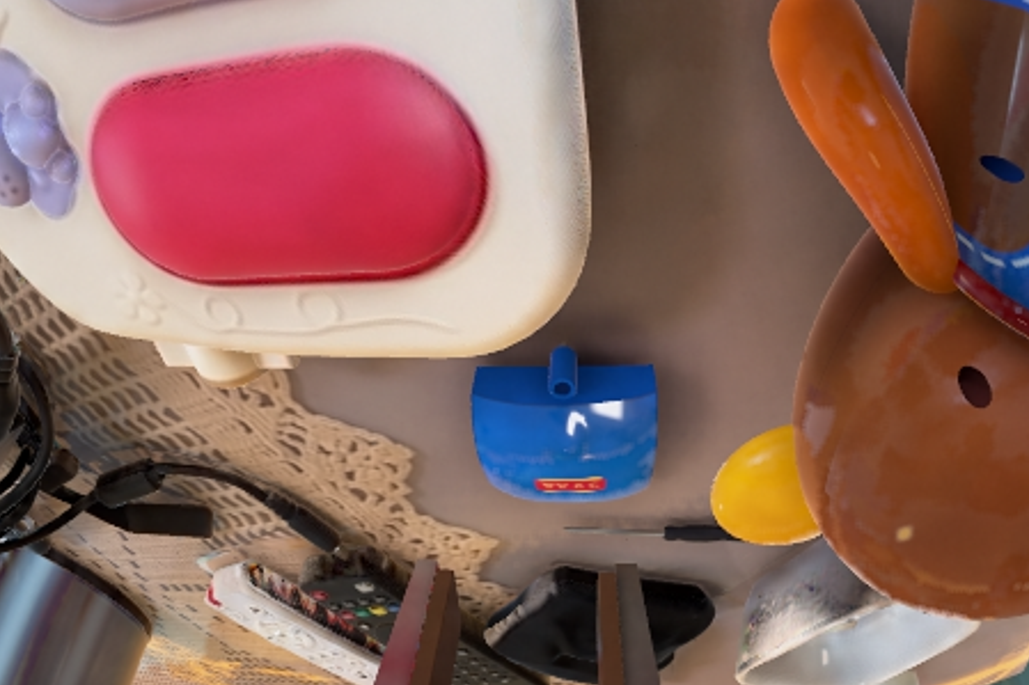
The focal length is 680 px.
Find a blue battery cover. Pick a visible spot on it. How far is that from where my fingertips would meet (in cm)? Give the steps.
Where the fingertips would meet: pixel (527, 598), depth ≈ 11.2 cm
Blue battery cover: pixel (599, 434), depth ≈ 17.3 cm
Ahead = object depth - fingertip depth = 17.3 - 11.2 = 6.1 cm
Right of the fingertips ≈ 1.5 cm
Down from the fingertips ≈ -1.5 cm
Straight-line distance = sqrt(ahead^2 + right^2 + down^2) = sqrt(6.1^2 + 1.5^2 + (-1.5)^2) = 6.5 cm
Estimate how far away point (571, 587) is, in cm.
24.2
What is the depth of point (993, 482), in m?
0.089
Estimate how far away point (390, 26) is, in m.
0.101
